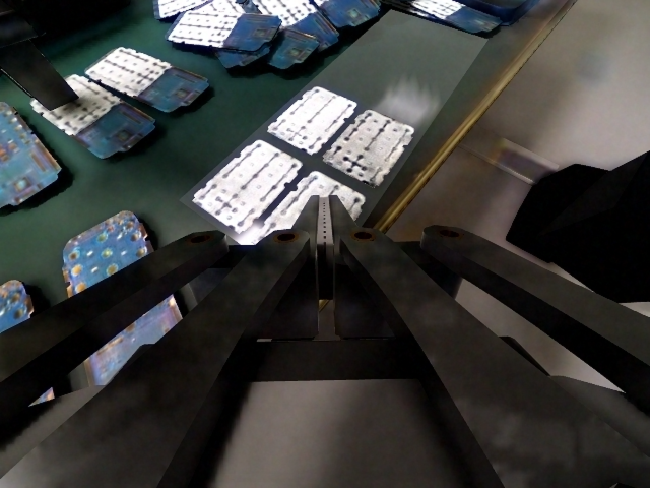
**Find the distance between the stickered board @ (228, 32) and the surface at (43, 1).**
18.5 centimeters

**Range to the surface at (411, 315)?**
2.4 centimeters

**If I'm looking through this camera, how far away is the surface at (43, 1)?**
19.1 centimeters

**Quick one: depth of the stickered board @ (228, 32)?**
19.1 centimeters

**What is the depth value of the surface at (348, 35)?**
20.5 centimeters

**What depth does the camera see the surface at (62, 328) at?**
2.3 centimeters

